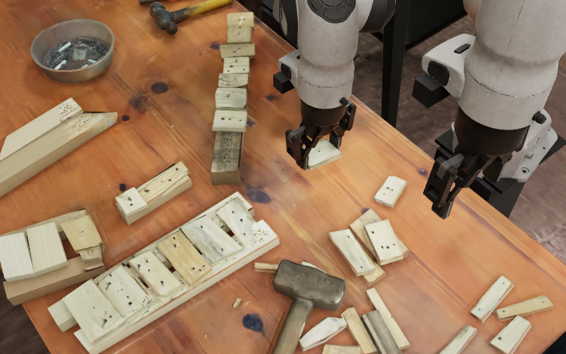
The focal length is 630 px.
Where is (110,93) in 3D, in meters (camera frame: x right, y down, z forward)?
(-0.369, -0.179, 1.354)

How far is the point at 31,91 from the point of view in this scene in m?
1.358

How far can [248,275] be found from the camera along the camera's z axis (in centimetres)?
107.4

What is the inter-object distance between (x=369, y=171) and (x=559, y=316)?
41.9 cm

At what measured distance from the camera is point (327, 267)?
108.4 cm

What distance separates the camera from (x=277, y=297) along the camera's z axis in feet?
3.437

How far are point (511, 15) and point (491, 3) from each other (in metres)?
0.023

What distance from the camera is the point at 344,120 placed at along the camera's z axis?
1.126 m

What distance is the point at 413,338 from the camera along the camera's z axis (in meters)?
1.001

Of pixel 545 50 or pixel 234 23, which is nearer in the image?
pixel 545 50

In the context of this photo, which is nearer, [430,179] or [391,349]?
[430,179]

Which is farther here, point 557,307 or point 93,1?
point 93,1

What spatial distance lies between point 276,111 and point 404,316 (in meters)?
0.514

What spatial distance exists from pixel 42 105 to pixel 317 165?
2.025ft

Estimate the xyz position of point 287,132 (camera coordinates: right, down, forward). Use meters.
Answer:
(0.008, -0.073, 1.044)

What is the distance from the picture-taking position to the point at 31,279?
1.043 metres

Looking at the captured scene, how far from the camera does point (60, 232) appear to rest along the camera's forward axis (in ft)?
3.617

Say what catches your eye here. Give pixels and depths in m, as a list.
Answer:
- white wedge (323,332): 0.998 m
- dark sledge mallet (301,279): 1.015 m
